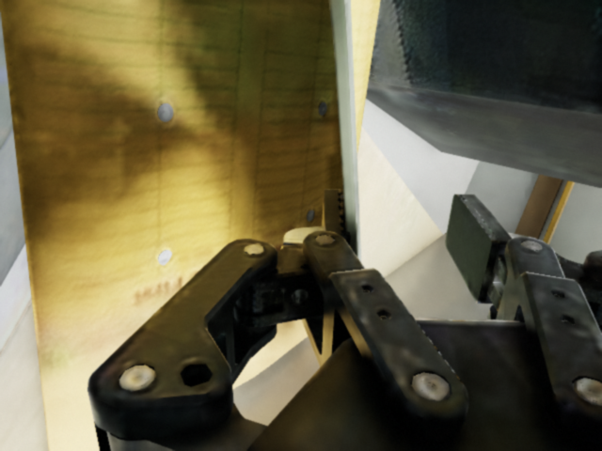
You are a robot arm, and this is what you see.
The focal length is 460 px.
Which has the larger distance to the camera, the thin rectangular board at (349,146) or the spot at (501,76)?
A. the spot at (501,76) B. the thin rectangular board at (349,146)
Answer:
A. the spot at (501,76)
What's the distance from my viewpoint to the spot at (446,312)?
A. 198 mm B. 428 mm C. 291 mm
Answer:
B. 428 mm
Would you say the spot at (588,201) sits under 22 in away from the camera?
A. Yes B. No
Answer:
B. No
